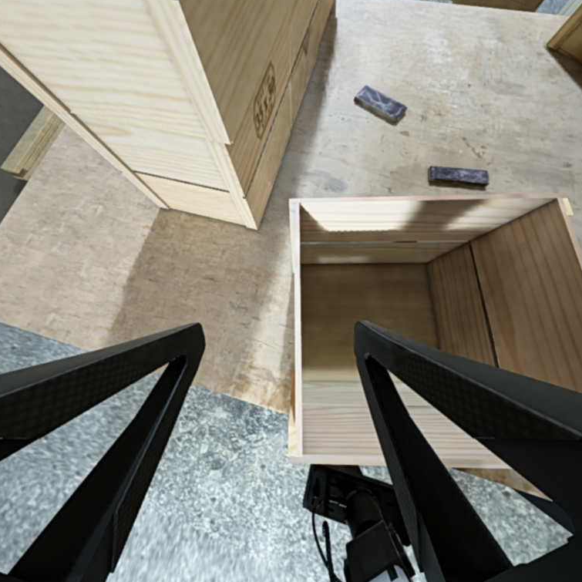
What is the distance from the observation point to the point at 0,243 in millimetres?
496

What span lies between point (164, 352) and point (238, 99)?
1.106 feet

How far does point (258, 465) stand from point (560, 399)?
1479 millimetres

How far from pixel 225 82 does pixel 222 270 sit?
334 mm

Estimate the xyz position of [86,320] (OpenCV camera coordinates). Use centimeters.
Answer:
(-52.0, 7.4, 44.2)

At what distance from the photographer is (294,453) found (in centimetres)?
17.2

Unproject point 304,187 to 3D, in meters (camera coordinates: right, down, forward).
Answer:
(0.041, -0.300, 0.499)

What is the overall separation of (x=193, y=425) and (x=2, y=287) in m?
1.10

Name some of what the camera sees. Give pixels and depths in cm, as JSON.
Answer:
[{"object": "narrow dark block", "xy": [441, 174], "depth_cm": 47.9}, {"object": "wooden crate", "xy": [299, 38], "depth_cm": 42.0}]

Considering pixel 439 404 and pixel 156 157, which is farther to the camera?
pixel 156 157

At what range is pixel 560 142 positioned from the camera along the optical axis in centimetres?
50.0

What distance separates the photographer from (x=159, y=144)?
29.5 cm

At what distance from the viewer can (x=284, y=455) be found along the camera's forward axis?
1.05m

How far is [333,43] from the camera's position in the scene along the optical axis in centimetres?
61.5

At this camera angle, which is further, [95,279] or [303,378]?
[95,279]

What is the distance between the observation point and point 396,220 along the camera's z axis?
10.39 inches

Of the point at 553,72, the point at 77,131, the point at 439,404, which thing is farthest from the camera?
the point at 553,72

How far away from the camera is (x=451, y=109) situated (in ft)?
1.76
